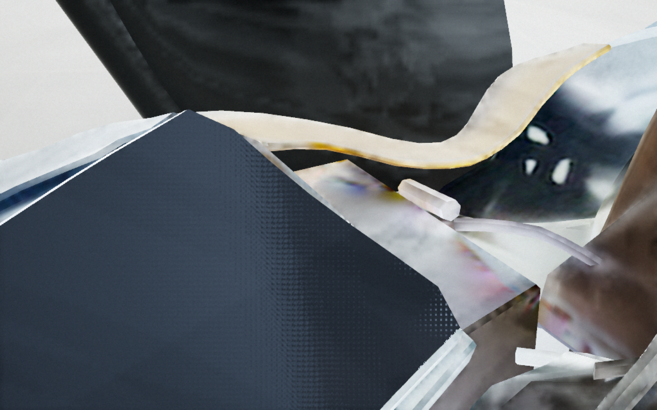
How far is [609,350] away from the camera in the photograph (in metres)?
0.37

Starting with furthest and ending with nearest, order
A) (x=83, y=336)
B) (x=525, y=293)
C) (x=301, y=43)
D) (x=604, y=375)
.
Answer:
1. (x=301, y=43)
2. (x=525, y=293)
3. (x=604, y=375)
4. (x=83, y=336)

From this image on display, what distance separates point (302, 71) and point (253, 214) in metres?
1.66

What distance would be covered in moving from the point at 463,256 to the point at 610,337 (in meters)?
0.04

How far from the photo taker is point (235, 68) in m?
1.95

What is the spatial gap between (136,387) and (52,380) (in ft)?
0.04

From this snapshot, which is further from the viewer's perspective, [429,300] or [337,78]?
[337,78]

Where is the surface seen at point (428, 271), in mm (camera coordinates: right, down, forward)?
(21, 14, 369)

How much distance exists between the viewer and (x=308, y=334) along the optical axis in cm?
29.2

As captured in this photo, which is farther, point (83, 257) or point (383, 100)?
point (383, 100)

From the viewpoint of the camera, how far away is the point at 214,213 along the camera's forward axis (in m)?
0.31

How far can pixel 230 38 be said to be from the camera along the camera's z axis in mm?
1945

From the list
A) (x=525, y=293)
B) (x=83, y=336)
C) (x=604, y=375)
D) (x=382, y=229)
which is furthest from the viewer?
(x=382, y=229)

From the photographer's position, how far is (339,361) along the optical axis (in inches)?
11.41

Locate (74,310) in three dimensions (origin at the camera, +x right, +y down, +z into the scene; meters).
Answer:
(-0.040, 0.017, 0.280)

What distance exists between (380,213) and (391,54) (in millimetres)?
1604

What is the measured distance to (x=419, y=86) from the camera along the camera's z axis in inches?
78.83

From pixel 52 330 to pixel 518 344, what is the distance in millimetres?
119

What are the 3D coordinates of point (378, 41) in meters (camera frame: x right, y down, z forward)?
(0.056, -0.183, 1.978)

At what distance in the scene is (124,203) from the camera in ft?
0.99

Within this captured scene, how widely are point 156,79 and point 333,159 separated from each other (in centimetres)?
22.0

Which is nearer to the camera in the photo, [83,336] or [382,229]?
[83,336]

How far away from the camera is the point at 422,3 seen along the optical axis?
6.597 ft
